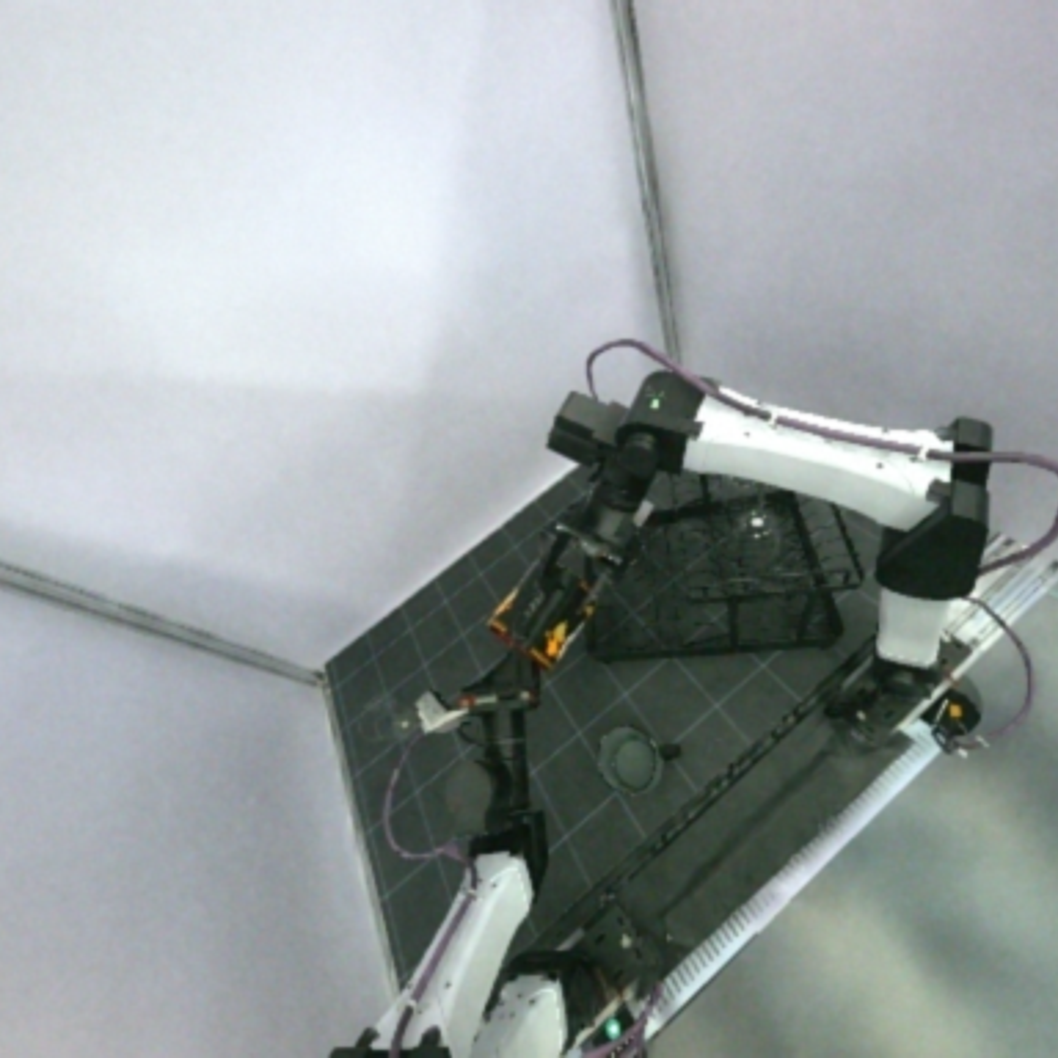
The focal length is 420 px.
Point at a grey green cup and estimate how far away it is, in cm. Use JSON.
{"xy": [621, 761], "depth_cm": 69.3}
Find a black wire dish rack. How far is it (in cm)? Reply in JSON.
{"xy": [665, 516], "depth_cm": 85.6}
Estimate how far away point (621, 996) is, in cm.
54.4
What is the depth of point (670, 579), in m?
0.846
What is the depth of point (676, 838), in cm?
62.2
